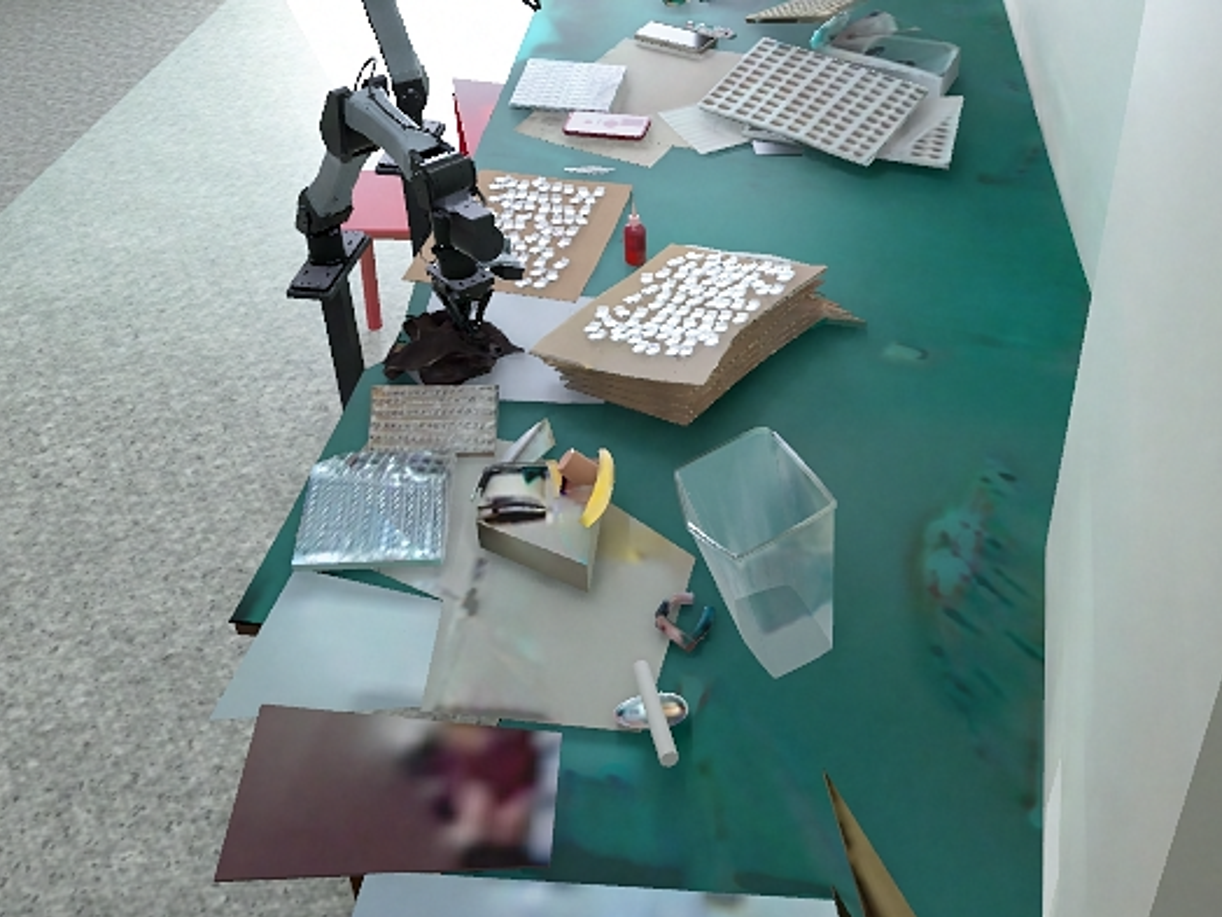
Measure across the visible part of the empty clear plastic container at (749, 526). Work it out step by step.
Physical span ≈ 17.6 cm
Edge pixels: (713, 578), (834, 517)
Span in pixels = √((834 − 713)² + (578 − 517)²) = 136 px
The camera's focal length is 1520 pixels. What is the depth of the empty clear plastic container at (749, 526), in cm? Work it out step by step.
Distance = focal length × physical span ÷ span in pixels = 1520 × 17.6 ÷ 136 = 196.7 cm
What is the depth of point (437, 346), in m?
2.401
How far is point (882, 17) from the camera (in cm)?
325.9
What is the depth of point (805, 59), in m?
3.088
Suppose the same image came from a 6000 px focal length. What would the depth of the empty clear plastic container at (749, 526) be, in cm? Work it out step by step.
Distance = focal length × physical span ÷ span in pixels = 6000 × 17.6 ÷ 136 = 776.5 cm
